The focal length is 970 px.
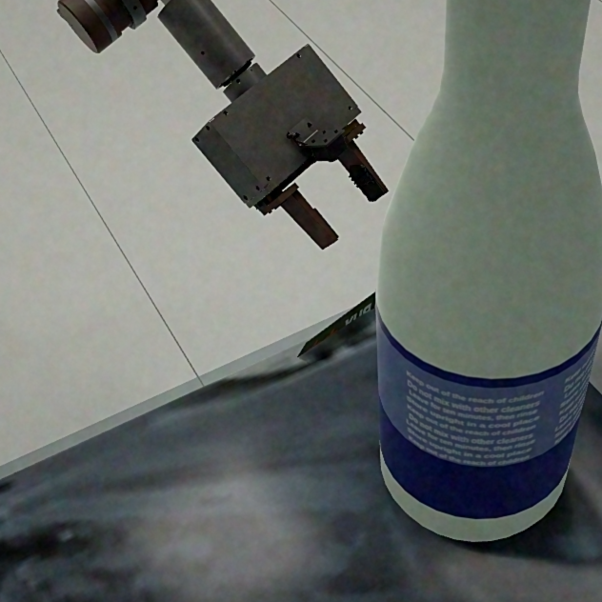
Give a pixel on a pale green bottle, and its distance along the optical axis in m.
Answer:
(467, 403), 0.280 m

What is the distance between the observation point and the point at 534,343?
0.861ft

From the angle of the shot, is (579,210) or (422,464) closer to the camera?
(579,210)

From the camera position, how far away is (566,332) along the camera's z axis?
10.42 inches

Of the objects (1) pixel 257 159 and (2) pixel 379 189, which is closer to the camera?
(1) pixel 257 159

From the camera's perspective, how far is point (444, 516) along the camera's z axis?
1.081ft

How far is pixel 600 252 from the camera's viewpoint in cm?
25.9

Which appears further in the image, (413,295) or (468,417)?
(468,417)

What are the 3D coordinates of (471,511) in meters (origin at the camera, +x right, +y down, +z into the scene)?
(0.057, 0.071, 0.322)

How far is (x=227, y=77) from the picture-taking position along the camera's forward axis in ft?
2.967

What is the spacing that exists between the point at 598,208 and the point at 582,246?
12 millimetres

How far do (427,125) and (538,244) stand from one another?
41 millimetres

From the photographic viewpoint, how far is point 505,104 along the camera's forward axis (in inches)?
8.90

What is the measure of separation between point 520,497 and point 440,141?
134 millimetres

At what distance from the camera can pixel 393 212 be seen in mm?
268

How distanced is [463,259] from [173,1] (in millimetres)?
708

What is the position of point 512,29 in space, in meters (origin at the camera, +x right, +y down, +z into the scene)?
(0.045, -0.058, 0.212)

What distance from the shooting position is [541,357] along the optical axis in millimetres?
267
